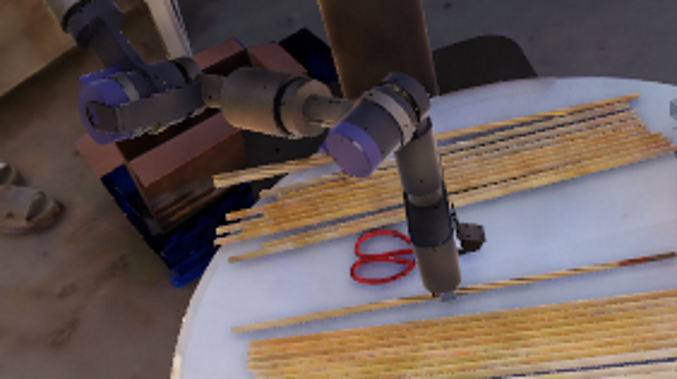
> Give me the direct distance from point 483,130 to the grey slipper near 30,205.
The actual distance between point 483,130 and the grey slipper near 30,205 is close to 1.55 meters.
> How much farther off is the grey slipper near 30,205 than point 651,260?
Relative to the camera, the grey slipper near 30,205 is deeper than point 651,260 by 1.41 meters.
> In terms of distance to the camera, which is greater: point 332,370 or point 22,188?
Measured from the camera, the farther of point 332,370 and point 22,188 is point 22,188.
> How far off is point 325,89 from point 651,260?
Point 651,260 and point 325,89 are 0.45 meters apart.
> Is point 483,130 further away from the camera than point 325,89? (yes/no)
Yes.
